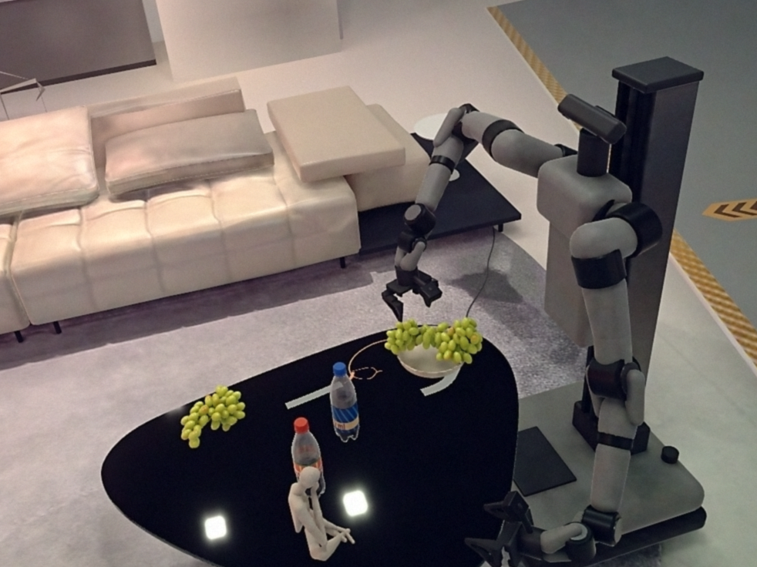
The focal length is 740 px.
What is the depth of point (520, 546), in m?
1.423
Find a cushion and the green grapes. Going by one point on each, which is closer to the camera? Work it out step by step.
Cushion: pixel (51, 161), depth: about 316.7 cm
Green grapes: pixel (462, 347), depth: about 199.8 cm
Compare the depths: 199.8 < 316.7
Closer to the camera: green grapes
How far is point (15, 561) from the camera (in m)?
2.144
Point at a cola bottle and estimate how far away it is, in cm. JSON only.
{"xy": [348, 421], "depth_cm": 181.9}
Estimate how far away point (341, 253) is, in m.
3.095
